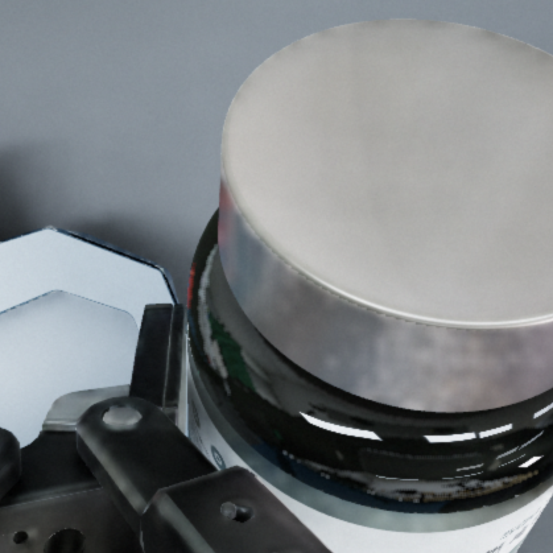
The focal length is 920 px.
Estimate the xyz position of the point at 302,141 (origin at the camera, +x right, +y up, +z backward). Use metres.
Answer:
(0.003, 0.017, -0.113)

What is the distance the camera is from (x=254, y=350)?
122 mm

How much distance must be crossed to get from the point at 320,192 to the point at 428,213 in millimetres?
13

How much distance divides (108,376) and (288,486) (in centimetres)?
20.7

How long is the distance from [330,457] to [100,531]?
1.19 inches

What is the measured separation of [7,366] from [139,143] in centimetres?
9.2

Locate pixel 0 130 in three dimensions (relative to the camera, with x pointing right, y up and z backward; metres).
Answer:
(-0.101, 0.054, -0.329)

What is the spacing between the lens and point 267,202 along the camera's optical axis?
0.349 ft

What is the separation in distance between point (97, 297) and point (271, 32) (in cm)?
11.7

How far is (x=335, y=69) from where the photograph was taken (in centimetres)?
12.2

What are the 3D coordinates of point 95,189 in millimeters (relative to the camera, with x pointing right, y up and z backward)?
(-66, 32, -330)

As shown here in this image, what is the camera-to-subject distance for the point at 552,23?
325mm

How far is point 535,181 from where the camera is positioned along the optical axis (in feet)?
0.364

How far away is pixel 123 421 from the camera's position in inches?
4.66

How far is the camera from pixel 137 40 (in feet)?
1.070

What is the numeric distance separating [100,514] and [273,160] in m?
0.049

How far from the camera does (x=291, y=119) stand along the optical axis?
115mm

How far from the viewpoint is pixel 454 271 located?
10.1 centimetres
